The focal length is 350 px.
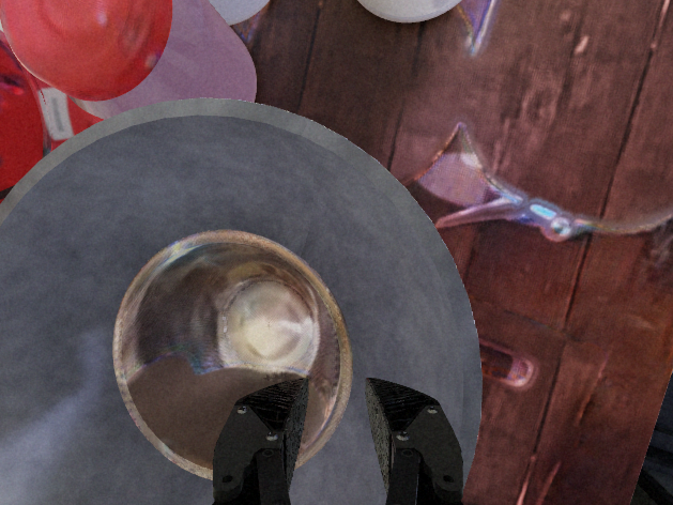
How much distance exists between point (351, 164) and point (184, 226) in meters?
0.18

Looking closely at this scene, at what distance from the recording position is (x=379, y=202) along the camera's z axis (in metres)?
0.19

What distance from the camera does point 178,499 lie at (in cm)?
27.9

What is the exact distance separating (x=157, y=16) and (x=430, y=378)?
10.55 inches

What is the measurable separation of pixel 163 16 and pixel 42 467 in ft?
1.01

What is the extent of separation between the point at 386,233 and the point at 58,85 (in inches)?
8.50

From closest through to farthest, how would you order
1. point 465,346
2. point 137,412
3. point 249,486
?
1. point 249,486
2. point 465,346
3. point 137,412

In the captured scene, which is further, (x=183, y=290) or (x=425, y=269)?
(x=183, y=290)

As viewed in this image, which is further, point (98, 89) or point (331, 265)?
point (331, 265)

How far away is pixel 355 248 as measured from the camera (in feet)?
0.90

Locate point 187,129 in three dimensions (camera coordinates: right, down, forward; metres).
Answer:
(-0.085, -0.070, 0.199)

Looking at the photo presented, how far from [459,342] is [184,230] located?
0.24m

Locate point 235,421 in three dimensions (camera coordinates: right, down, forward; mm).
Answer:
(-40, 67, 139)

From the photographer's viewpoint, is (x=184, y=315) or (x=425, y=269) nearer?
(x=425, y=269)

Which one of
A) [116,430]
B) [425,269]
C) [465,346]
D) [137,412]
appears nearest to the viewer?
[465,346]

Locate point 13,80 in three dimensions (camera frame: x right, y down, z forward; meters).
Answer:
(-0.250, -0.133, 0.271)

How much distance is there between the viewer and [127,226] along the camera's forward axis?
0.27 m

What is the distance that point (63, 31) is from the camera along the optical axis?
20.4cm

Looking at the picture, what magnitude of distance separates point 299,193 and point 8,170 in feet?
0.79

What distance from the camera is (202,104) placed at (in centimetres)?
18.2

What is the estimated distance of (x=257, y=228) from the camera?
0.31m

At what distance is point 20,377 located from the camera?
247 mm

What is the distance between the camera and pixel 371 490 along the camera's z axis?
0.24 metres
